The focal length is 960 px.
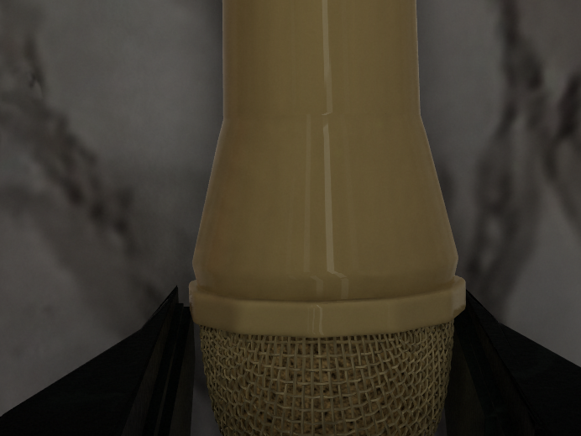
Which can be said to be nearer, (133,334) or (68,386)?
(68,386)

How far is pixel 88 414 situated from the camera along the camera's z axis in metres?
0.137

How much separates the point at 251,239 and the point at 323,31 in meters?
0.036

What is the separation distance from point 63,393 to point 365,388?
0.049 metres

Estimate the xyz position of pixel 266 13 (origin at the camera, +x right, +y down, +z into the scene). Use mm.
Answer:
(-4, -34, 160)

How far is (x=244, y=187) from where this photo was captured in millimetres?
161

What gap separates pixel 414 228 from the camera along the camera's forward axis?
160 millimetres

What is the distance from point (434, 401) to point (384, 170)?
4.3 centimetres

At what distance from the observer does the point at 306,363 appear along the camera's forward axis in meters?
0.157

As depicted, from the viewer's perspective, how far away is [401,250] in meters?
0.157

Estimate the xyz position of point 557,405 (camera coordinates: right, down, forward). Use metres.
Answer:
(0.039, 0.027, 0.138)

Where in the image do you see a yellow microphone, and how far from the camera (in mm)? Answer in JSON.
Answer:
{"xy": [308, 311], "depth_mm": 153}

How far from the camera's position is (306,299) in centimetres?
15.5

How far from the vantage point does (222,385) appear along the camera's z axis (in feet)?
0.546

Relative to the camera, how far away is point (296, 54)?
0.158 meters
